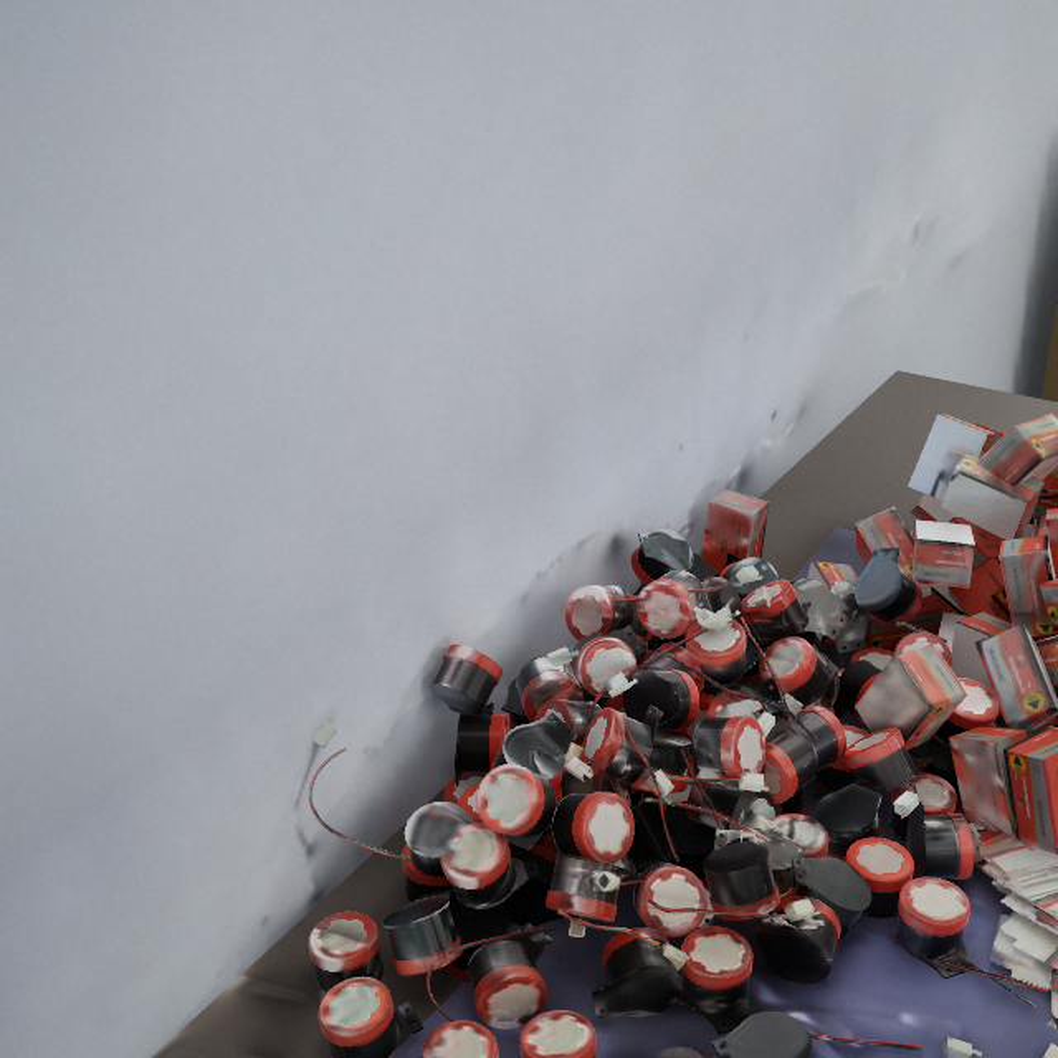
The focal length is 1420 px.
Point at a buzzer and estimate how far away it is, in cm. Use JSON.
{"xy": [933, 931], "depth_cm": 106.2}
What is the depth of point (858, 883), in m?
1.10
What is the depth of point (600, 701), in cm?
124.4
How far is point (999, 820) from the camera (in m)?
1.17
